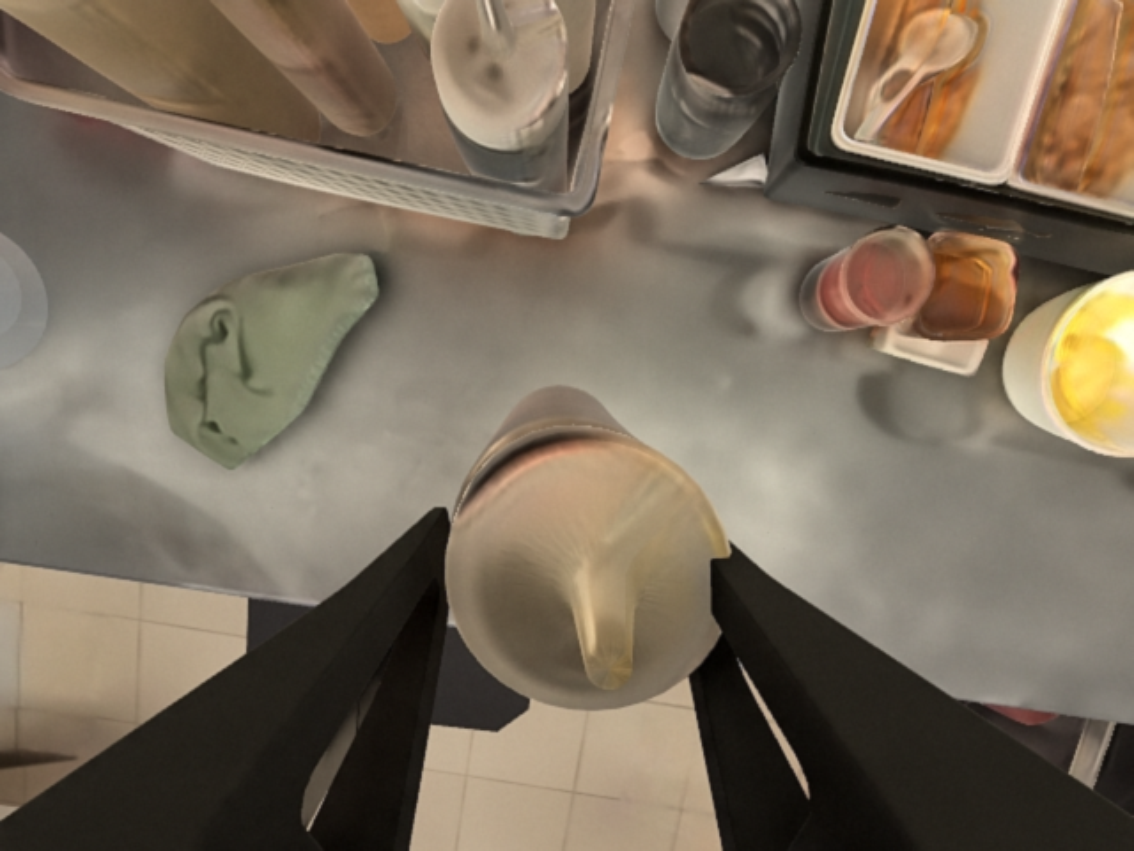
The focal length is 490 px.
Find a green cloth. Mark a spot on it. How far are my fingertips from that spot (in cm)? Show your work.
Where the fingertips would meet: pixel (560, 525), depth ≈ 11.1 cm
Green cloth: pixel (279, 337), depth ≈ 30.4 cm
Ahead = object depth - fingertip depth = 30.4 - 11.1 = 19.3 cm
Right of the fingertips ≈ -17.8 cm
Down from the fingertips ≈ -7.7 cm
Distance = √(ahead² + right² + down²) = √(19.3² + (-17.8)² + (-7.7)²) = 27.4 cm
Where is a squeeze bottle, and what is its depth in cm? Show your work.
Position in the image: (544, 561)
Edge pixels: (467, 475), (701, 664)
Span in the image = √((701 - 467)² + (664 - 475)²) = 301 px
Physical span ≈ 5.2 cm
Distance from the camera = focal length × physical span / span in the image = 490 × 5.2 / 301 = 8.5 cm
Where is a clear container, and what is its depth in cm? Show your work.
Position in the image: (704, 114)
Edge pixels: (666, 59), (779, 89)
Span in the image = √((779 - 666)² + (89 - 59)²) = 117 px
Physical span ≈ 5.9 cm
Distance from the camera = focal length × physical span / span in the image = 490 × 5.9 / 117 = 24.7 cm
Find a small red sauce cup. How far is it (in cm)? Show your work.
Position in the image: (877, 284)
Edge pixels: (880, 351), (924, 238)
Span in the image = √((924 - 880)² + (351 - 238)²) = 121 px
Physical span ≈ 6.8 cm
Distance from the camera = focal length × physical span / span in the image = 490 × 6.8 / 121 = 27.5 cm
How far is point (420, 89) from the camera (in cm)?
31.0
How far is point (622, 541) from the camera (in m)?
0.077
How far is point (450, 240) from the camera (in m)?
0.327
